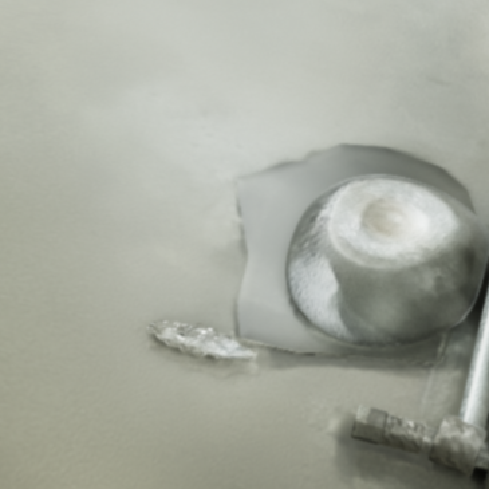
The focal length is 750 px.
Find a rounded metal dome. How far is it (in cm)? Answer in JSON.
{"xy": [414, 257], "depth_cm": 69.7}
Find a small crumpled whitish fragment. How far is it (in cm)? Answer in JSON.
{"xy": [176, 335], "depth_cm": 65.9}
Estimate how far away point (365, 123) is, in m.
0.95
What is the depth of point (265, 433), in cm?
61.0
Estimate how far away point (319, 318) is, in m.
0.68
